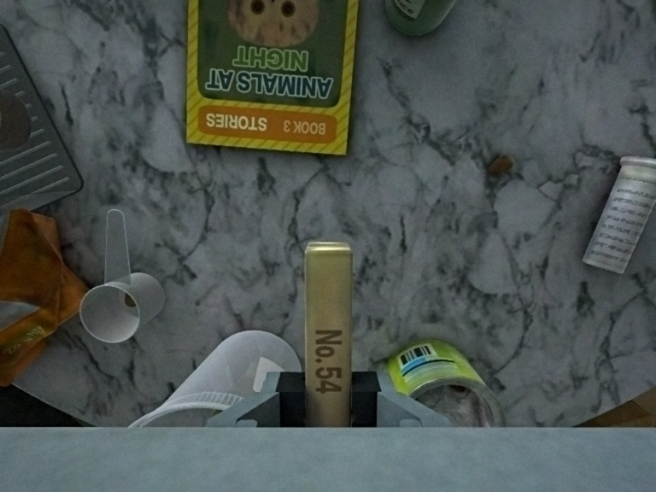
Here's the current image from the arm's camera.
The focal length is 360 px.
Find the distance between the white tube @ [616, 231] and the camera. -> 28 centimeters
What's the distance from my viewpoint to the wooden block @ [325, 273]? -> 12 centimeters
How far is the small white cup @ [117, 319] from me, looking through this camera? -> 31 centimeters
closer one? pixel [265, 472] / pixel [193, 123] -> Pixel [265, 472]
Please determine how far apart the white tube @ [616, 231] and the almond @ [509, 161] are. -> 10 centimeters
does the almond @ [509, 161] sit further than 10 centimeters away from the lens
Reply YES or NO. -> YES
